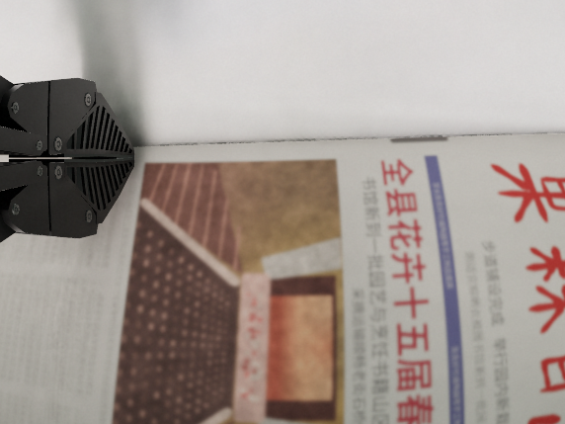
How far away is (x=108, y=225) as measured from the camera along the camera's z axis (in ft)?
0.615

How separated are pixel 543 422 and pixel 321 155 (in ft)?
0.510

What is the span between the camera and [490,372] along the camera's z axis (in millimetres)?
159

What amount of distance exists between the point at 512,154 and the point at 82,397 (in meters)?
0.222

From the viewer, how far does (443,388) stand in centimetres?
15.8

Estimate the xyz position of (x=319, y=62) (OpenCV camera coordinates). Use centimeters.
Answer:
(1.7, -6.4, 18.2)

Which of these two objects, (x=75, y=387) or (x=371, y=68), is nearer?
(x=75, y=387)

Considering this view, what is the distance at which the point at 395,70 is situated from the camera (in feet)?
0.602

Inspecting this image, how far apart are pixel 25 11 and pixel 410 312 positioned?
217 millimetres

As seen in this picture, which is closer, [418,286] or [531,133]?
[418,286]

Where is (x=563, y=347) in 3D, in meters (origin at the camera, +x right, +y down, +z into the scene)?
(0.122, 0.062, 0.159)

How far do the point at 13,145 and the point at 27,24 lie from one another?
0.107 meters

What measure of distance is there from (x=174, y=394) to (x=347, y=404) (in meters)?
0.066

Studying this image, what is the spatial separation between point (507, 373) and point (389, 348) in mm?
52

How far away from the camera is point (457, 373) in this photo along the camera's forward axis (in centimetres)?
16.0

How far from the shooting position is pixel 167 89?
0.619 ft

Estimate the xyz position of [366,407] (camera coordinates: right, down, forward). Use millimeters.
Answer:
(33, 76, 157)

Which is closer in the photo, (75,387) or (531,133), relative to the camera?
(75,387)

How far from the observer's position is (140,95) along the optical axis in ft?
0.624

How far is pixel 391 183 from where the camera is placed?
19.1cm

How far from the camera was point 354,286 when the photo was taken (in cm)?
17.5
